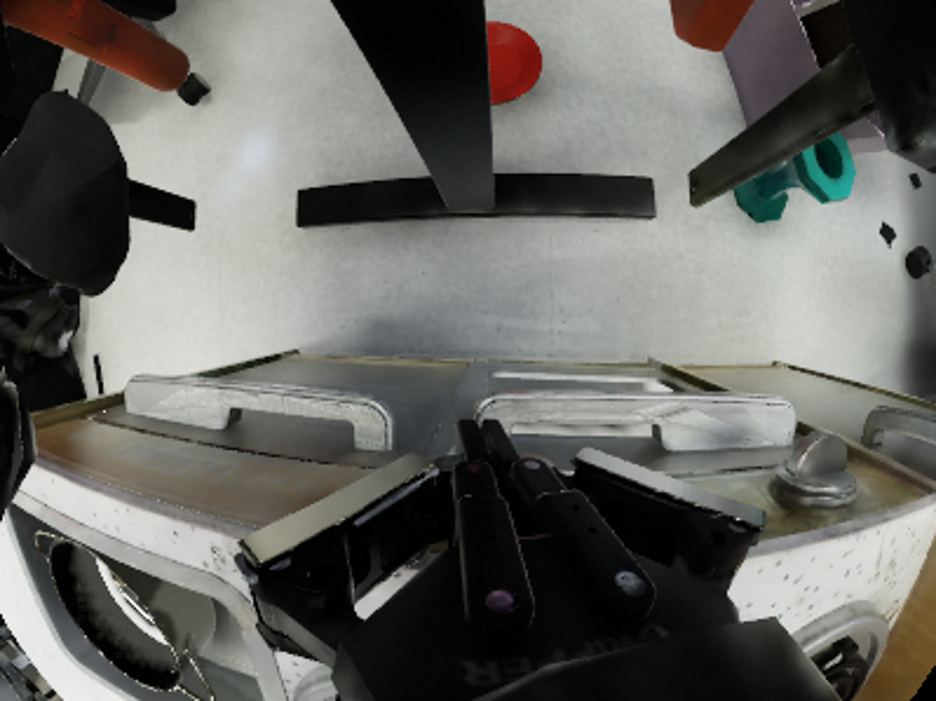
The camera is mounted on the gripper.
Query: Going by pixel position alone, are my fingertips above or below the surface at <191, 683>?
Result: Above
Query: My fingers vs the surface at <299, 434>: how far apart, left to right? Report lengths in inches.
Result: 4 inches left
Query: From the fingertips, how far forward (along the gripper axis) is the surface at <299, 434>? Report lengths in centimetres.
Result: 13 centimetres
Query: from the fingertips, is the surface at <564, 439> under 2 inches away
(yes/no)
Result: No
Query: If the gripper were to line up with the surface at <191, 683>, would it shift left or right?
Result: Left
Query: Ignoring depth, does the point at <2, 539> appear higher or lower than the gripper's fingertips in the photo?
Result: Lower
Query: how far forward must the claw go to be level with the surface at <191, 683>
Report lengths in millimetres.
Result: 9 millimetres
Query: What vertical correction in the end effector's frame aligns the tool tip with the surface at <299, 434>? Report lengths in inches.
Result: 2 inches down
